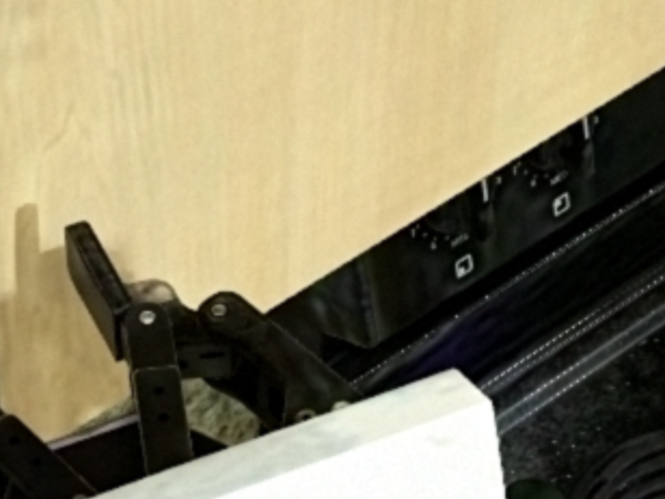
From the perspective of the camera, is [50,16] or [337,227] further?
[337,227]

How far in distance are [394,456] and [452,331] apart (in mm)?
931

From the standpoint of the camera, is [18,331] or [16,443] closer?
[16,443]

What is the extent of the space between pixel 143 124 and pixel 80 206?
0.032 metres

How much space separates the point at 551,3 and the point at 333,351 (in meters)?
0.558

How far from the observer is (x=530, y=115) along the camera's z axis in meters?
0.906

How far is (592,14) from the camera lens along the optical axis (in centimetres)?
89.2

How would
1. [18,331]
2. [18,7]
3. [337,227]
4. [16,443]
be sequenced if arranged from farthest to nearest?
[337,227] > [18,331] > [18,7] > [16,443]

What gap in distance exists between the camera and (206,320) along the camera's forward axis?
66.0 centimetres

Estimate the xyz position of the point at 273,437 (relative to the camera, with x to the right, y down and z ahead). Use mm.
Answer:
(-13, 40, 526)

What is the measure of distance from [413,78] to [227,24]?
0.349 ft

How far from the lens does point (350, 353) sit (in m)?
1.417

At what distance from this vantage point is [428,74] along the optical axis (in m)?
0.843

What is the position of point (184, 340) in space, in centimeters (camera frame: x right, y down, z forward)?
(-4.0, 2.4, 66.2)

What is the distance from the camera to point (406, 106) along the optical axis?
84.6cm

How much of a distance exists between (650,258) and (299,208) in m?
0.755

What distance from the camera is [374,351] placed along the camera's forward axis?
142.1cm

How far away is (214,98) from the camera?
30.24 inches

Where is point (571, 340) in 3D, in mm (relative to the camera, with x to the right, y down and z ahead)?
(148, 56, 1541)

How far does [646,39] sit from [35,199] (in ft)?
0.946

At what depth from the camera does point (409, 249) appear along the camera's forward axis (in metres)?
1.333

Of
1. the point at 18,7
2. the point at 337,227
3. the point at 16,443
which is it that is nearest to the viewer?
the point at 16,443
